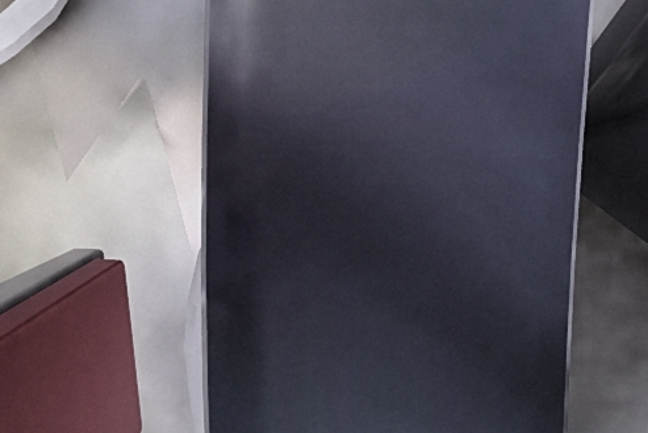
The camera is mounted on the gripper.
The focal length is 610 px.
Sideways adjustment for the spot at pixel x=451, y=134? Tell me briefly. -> 0.3 in to the right, roughly.
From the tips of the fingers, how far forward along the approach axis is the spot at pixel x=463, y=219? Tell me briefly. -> The spot at pixel x=463, y=219 is 0.3 in ahead.
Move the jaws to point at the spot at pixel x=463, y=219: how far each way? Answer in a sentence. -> Move the gripper 0.3 in to the right and 0.6 in up.
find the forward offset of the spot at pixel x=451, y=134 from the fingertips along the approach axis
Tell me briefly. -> 0.4 in from the fingertips.
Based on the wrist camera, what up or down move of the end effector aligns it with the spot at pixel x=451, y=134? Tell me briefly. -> About 1.0 in up.
